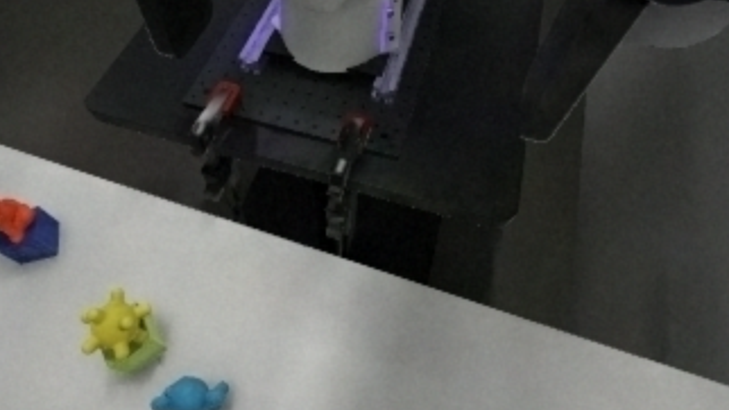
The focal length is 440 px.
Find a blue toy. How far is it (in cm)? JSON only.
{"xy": [191, 395], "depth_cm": 44.7}
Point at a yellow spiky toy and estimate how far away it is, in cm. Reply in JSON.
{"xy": [107, 327], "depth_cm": 46.2}
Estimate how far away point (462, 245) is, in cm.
124.5
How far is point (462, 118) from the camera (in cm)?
58.2
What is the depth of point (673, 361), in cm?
70.7
